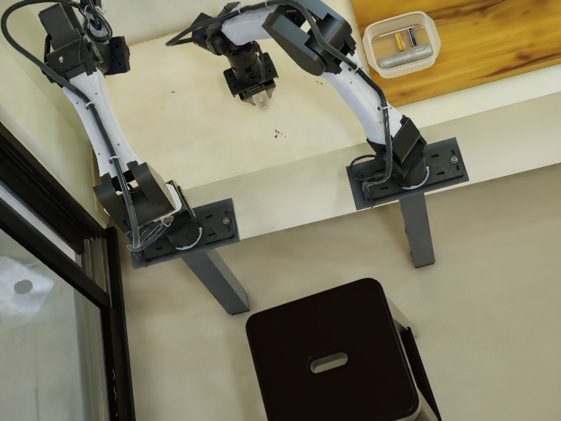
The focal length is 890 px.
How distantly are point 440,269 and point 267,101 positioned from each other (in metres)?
0.595

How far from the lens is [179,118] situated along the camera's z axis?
1915 millimetres

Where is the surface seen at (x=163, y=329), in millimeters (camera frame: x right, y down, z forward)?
(-289, 294, 2199)

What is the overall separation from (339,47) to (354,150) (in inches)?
15.26

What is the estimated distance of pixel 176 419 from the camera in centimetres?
209.5

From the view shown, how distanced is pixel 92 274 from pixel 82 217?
16.1 cm

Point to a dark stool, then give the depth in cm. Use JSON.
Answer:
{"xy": [348, 332], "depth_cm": 163.9}

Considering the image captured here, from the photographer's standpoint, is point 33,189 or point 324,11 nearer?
point 324,11

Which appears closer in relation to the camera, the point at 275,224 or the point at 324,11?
the point at 324,11

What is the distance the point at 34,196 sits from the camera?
2005 millimetres

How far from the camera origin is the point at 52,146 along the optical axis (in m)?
2.111

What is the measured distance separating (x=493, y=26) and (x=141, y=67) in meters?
0.772

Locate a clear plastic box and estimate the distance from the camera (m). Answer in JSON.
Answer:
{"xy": [384, 44], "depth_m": 1.858}

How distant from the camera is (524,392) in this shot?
6.401 feet

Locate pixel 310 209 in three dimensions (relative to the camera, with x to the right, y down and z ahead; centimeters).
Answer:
(6.9, -0.2, 202.6)

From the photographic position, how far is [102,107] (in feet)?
4.493

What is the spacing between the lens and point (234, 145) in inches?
73.09

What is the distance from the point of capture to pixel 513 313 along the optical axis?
2029 mm
